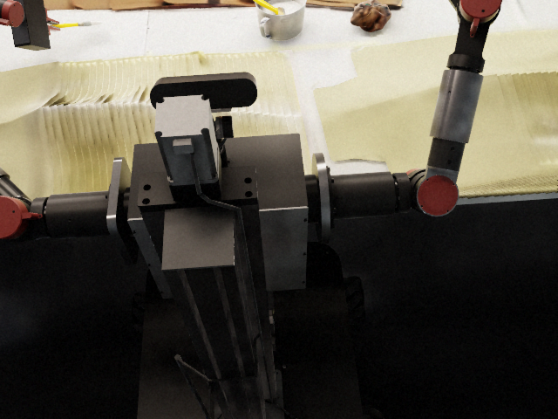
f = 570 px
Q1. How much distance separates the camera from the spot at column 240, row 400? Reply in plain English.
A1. I'd estimate 3.5 ft.

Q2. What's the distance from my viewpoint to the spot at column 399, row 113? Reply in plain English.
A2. That's 4.4 ft.

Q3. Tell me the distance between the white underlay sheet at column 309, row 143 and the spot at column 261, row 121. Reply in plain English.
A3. Just about 0.4 ft.

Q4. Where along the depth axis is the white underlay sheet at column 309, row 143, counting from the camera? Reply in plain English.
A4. It's 4.4 ft away.

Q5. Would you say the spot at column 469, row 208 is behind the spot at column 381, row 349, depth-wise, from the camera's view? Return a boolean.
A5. True

